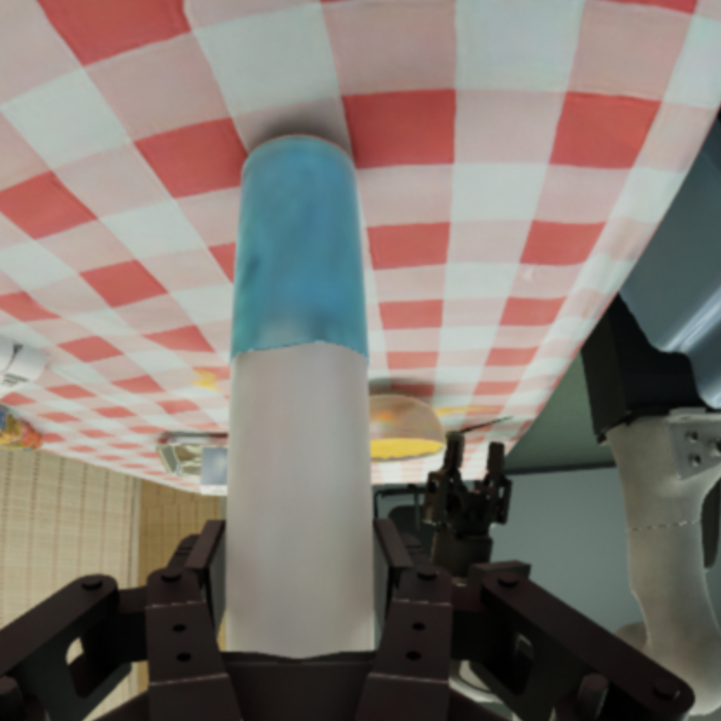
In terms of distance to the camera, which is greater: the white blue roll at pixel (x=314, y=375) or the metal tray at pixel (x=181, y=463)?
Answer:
The metal tray
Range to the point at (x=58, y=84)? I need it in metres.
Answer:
0.137 m
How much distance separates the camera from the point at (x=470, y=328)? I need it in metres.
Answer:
0.349 m
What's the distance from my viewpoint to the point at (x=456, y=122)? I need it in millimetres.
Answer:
177 mm
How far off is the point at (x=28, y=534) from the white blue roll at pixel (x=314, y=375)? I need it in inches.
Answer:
37.0 in
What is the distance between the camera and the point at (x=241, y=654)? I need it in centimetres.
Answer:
7.8 cm
